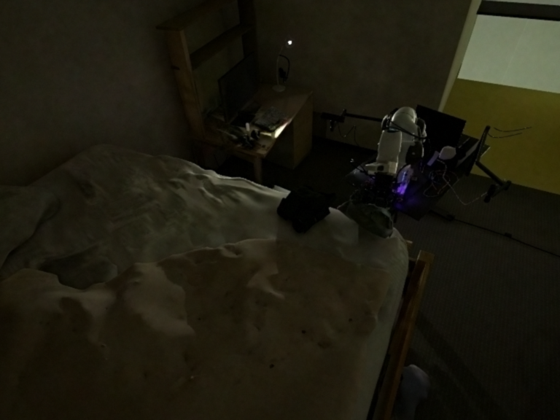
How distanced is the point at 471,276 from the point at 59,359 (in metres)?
2.728

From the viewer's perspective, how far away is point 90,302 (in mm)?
1169

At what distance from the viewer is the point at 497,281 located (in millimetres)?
2632

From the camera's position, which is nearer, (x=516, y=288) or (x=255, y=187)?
(x=255, y=187)

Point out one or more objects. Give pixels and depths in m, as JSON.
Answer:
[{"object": "screen", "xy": [243, 90], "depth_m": 2.931}, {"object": "dark clothing", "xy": [307, 203], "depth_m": 1.489}, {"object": "grey cloth", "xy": [359, 212], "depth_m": 1.314}]

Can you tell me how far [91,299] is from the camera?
3.877 ft

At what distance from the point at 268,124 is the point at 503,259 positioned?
2.259 metres

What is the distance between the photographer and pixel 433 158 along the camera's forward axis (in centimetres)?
214.1

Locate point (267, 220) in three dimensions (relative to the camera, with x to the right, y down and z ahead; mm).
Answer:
(-59, 49, 1571)

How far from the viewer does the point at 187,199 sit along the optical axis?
5.567ft

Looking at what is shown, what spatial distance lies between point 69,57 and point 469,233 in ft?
10.711

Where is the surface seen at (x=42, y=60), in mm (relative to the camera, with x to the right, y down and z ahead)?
(-1307, -821, 1866)

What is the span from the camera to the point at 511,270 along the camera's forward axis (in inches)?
106.00

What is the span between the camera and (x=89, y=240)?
1.524 metres

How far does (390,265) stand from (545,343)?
1.730 metres

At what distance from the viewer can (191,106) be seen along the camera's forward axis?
8.997 ft

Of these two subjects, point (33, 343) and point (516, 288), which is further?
point (516, 288)

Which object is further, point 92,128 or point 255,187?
point 92,128
